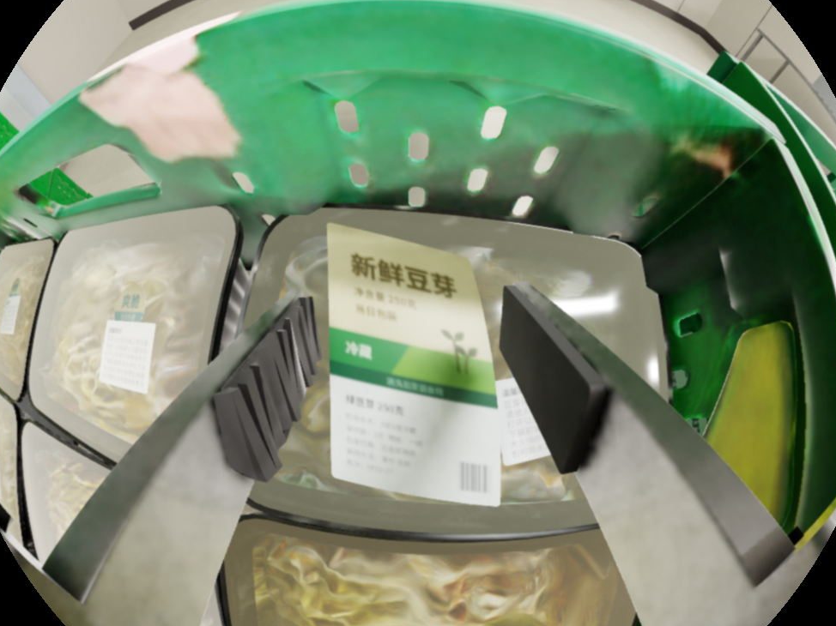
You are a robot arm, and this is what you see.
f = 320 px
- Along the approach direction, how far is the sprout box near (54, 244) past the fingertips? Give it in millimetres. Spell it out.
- Sixty-one millimetres.
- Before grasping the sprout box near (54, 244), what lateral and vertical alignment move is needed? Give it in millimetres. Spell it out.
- Left: two hundred sixty millimetres, up: thirty-three millimetres.
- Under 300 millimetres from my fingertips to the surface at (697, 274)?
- Yes.
